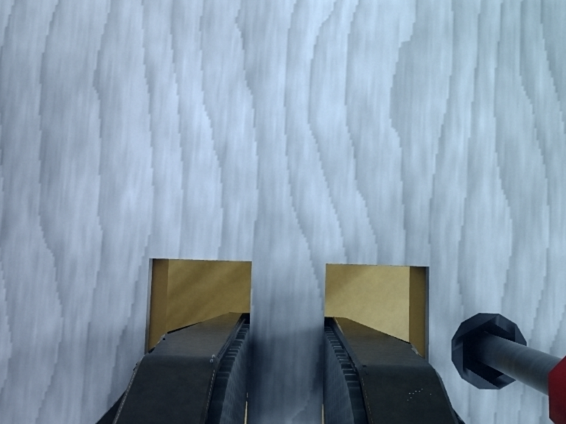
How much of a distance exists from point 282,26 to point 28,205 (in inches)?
1.70

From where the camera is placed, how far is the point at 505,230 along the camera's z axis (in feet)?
0.258

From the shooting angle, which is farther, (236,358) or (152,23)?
(152,23)

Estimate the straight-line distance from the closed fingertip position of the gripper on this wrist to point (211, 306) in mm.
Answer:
104

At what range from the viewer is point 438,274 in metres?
0.078

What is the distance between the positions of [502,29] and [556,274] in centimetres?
3.5

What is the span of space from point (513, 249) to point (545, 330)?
0.038 ft

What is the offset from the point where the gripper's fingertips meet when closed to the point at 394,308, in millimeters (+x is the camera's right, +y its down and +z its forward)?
(35, 14, 102)

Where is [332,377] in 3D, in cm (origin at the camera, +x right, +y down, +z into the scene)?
(0.6, 1.9, 6.7)

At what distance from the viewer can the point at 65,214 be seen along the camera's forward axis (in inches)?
3.13

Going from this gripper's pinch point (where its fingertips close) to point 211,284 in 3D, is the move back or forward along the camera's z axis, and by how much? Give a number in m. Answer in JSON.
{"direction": "forward", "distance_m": 0.101}

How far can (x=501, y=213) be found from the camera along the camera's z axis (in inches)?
3.11

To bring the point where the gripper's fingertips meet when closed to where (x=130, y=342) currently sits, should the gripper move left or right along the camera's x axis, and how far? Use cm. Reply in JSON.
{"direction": "left", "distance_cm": 2.1}

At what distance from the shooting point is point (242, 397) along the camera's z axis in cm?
7.1

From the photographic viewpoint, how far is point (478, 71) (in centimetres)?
8.1

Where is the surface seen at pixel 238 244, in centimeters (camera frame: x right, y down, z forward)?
(-0.6, 0.4, 7.9)

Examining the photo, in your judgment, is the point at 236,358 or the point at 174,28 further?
the point at 174,28

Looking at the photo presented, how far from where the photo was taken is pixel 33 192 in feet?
0.262

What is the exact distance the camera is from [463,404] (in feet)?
0.252

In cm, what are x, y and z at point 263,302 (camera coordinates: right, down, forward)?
(-0.3, 1.2, 7.8)

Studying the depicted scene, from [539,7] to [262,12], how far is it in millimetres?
39

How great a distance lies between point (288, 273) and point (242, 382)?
0.016 meters

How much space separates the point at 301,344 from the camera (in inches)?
3.06

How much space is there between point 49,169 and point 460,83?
5.8 cm
